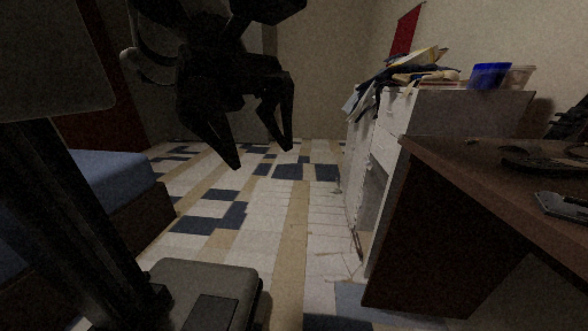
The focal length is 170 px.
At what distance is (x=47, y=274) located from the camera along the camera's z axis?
368mm

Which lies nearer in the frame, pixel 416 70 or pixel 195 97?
pixel 195 97

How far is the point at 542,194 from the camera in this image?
0.196m

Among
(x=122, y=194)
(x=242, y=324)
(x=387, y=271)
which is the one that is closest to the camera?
(x=242, y=324)

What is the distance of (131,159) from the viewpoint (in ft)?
3.095

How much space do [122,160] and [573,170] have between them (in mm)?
1494

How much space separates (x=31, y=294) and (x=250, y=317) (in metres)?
0.775

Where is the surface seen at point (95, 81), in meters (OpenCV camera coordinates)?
(-0.320, -0.136, 0.275)

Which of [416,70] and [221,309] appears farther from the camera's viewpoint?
[416,70]

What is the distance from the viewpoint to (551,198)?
0.183 m

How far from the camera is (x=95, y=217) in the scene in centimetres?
38.6

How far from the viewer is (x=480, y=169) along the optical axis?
0.274m

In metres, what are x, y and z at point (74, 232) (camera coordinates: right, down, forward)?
(-0.460, 0.141, 0.356)

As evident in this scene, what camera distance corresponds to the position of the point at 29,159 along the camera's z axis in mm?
286

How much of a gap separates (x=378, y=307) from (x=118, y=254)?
3.209ft

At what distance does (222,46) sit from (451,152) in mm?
434

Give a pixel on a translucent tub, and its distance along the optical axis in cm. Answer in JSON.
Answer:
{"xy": [510, 82], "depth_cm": 49.7}

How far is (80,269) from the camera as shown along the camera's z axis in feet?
1.181
